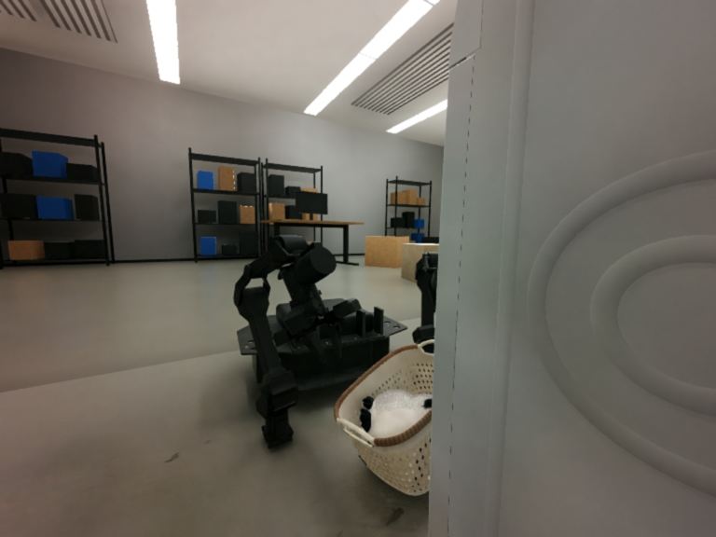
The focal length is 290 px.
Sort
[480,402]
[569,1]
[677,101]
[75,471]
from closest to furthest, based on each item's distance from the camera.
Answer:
[677,101] < [569,1] < [480,402] < [75,471]

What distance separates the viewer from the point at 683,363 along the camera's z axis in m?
0.205

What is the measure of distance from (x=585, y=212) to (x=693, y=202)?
61 millimetres

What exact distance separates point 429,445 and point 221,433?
1.780 ft

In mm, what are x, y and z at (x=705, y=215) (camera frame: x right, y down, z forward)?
(231, -35, 194)

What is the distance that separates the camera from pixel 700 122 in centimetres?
19.3

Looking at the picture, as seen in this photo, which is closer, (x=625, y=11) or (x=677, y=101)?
(x=677, y=101)

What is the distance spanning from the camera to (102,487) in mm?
588

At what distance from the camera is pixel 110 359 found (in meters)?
1.186

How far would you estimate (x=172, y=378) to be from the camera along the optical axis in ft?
3.398

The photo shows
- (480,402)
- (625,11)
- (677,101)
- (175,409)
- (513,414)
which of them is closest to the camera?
(677,101)

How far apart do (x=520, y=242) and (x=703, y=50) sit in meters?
0.171

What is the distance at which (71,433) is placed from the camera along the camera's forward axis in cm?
74.6

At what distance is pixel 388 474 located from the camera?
21.31 inches

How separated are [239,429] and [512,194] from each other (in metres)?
0.830

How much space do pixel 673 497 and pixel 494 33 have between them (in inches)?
17.45

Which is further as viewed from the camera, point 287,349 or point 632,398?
point 287,349

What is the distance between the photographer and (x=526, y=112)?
0.290m

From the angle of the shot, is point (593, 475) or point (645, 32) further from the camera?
point (593, 475)

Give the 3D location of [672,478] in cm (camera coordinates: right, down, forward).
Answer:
(23.1, 15.4, 21.3)

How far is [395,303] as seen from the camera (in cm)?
220.4

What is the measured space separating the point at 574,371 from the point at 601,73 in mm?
255

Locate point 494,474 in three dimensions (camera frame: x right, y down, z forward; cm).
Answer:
(16.0, 24.1, 34.1)
